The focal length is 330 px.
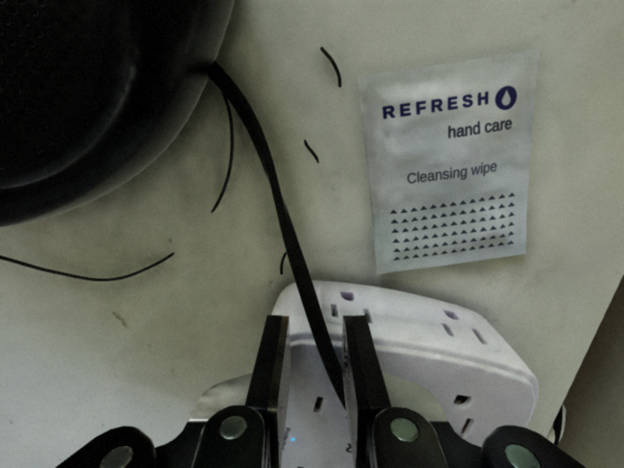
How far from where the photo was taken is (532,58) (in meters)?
0.120

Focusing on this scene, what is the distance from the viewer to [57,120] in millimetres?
81

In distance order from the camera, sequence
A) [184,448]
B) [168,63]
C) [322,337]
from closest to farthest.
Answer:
[184,448], [168,63], [322,337]

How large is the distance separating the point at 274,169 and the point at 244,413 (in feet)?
0.223

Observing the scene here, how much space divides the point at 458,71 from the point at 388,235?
67 millimetres

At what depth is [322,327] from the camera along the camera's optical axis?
10.7 cm

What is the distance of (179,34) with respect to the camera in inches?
3.25

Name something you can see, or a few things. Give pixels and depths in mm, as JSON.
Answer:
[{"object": "small white packet", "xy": [457, 181], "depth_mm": 133}]

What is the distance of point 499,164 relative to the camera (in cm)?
13.2

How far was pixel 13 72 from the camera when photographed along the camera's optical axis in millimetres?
77

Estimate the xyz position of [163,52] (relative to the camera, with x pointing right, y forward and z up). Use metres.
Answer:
(-0.037, 0.083, 0.045)

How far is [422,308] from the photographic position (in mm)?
139

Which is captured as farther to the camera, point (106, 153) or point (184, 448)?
point (106, 153)

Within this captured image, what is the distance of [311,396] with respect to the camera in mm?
120

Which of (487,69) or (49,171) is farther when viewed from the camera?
(487,69)

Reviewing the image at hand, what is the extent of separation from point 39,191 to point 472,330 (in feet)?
0.513

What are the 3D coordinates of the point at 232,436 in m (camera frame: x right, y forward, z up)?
(-0.014, 0.060, -0.037)

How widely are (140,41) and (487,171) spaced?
0.125 metres
